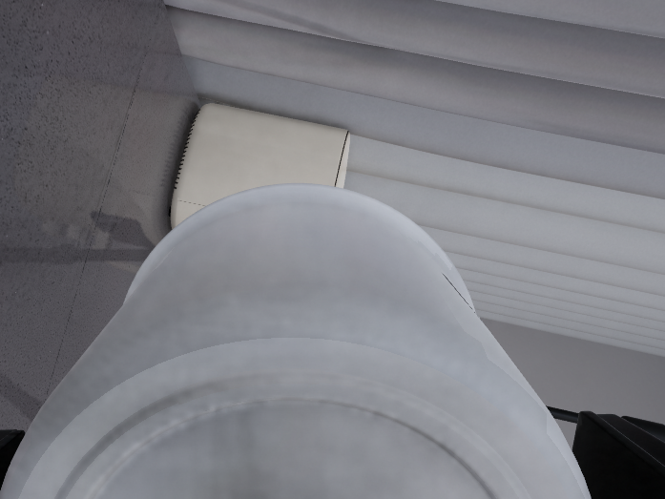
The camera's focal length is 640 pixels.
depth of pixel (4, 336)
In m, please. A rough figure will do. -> about 0.64 meters
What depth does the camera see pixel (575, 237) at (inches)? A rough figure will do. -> about 57 inches
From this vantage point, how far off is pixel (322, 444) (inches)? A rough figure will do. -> about 3 inches
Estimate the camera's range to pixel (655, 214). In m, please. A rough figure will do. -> about 1.24 meters
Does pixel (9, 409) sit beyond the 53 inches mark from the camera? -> no
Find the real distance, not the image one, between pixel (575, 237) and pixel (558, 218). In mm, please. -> about 66 millimeters
